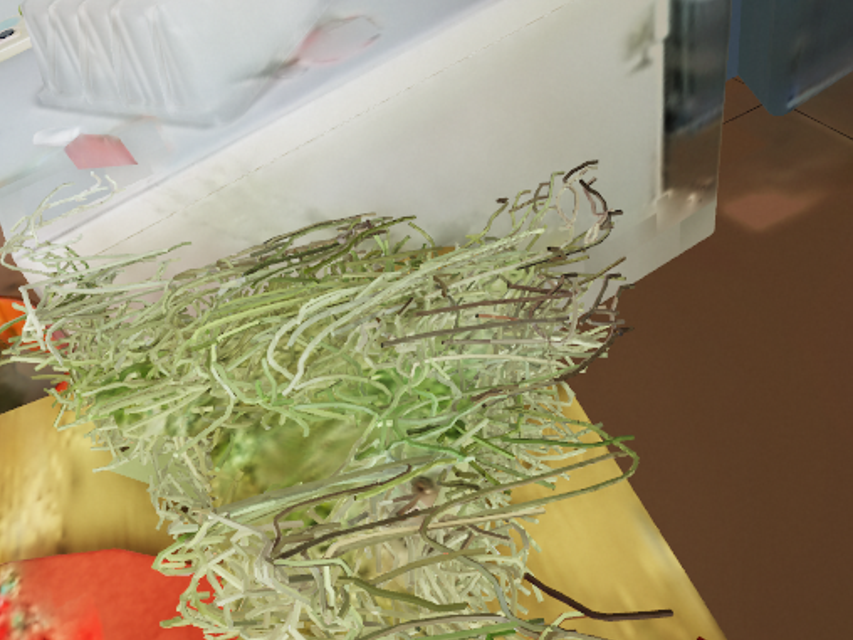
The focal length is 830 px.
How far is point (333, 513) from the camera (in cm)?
25.8
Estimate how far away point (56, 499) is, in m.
0.419
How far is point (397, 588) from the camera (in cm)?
25.0
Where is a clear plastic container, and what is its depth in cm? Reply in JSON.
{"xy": [118, 41], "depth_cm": 62.0}
